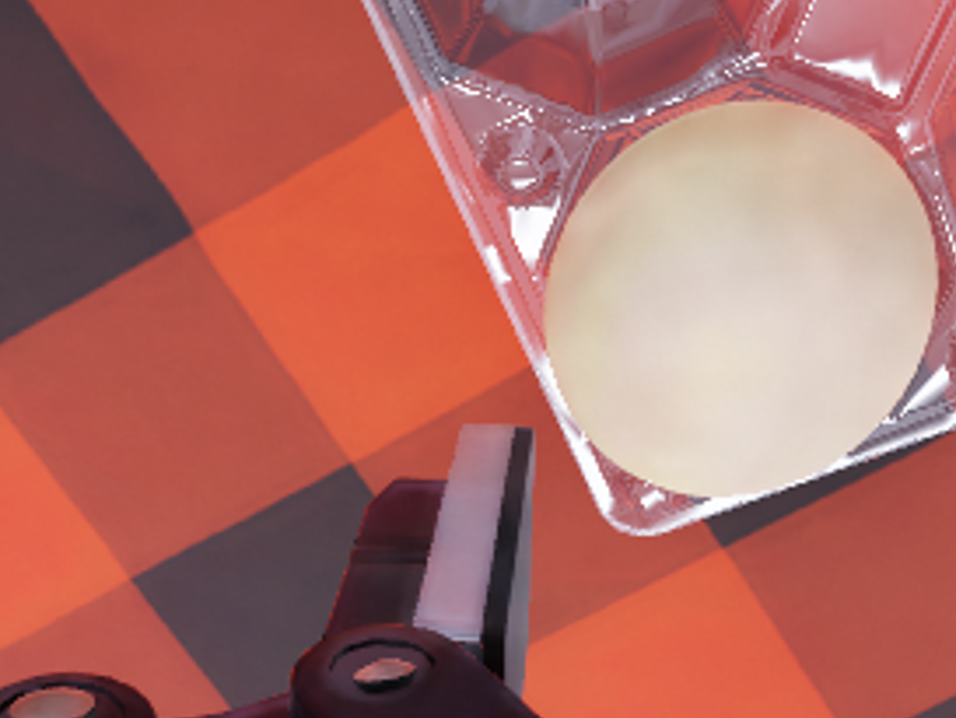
Before I do anything, I need to know how wide the egg at [702, 366] is. Answer in inches. Round it. Don't use digits. -> two inches
Need depth of the egg at [702, 366] from the camera. Answer in inches. Round it. Don't use digits. -> seven inches
